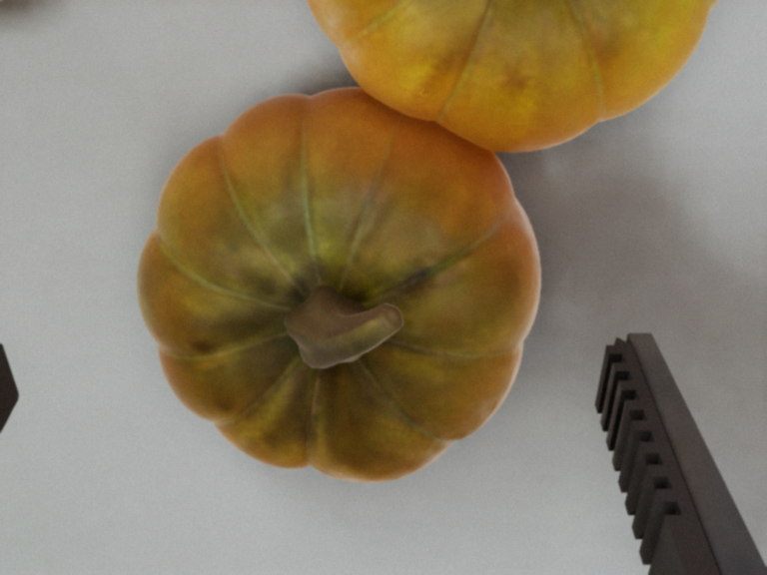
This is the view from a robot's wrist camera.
Work out how far the orange pumpkin at pixel (345, 353) is from the camera's viewpoint.
1: 51.5cm 2: 26.6cm 3: 13.7cm
3
Planning a pinch grasp: is the orange pumpkin at pixel (345, 353) narrower than the 20cm finger gap?
1: No 2: Yes
2
